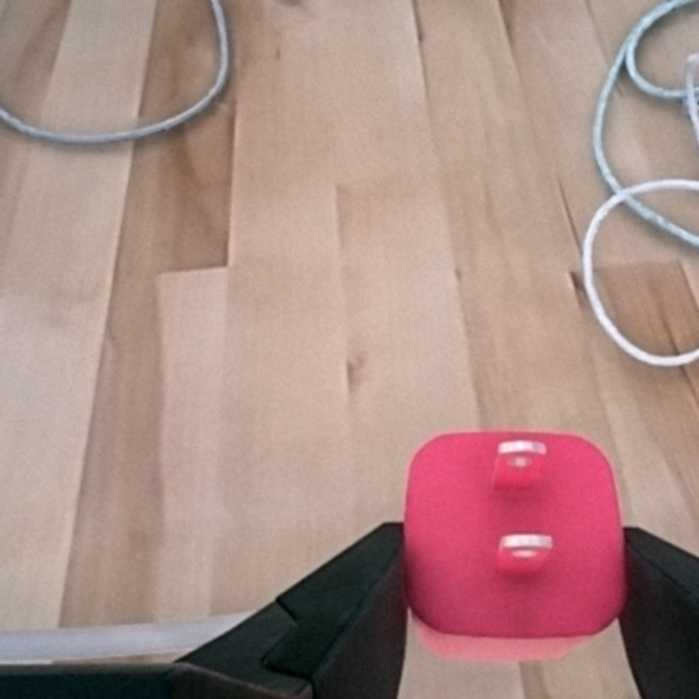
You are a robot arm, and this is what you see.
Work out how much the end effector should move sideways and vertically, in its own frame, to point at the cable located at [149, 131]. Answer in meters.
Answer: 0.148m to the left and 0.095m up
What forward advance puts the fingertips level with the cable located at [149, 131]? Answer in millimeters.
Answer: 215mm
